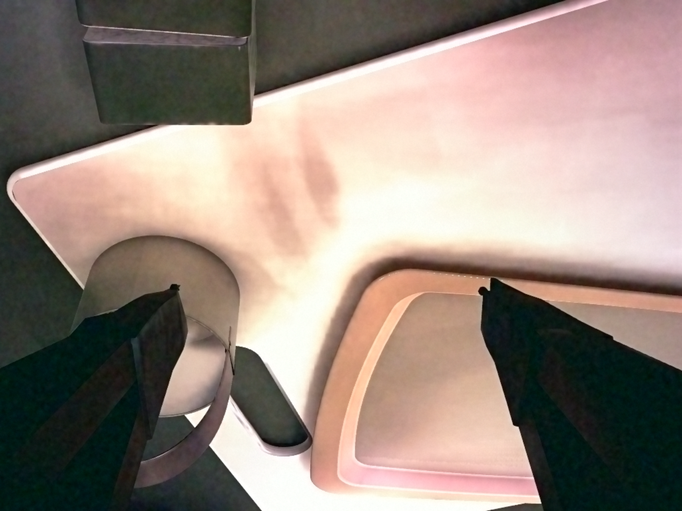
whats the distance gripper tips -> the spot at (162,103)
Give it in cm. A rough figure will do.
6 cm
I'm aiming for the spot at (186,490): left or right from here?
left
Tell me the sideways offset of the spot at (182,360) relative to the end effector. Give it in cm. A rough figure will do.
left by 6 cm
